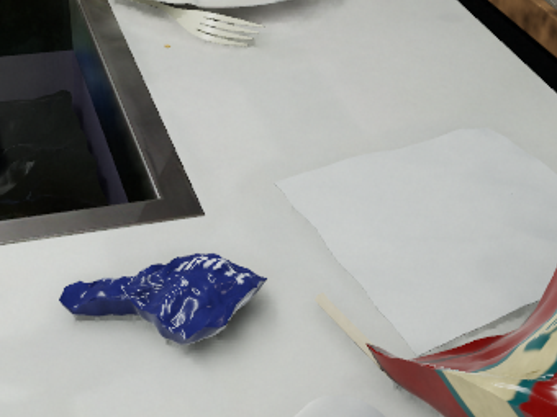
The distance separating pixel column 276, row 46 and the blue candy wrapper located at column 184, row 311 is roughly 0.251 meters.
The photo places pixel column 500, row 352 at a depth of 0.374 meters.
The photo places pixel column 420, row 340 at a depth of 0.400 meters.
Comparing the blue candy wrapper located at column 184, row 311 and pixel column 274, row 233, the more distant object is pixel column 274, row 233.
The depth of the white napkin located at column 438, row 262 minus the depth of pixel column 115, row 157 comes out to -0.146 meters.
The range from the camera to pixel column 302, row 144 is 0.520 meters.
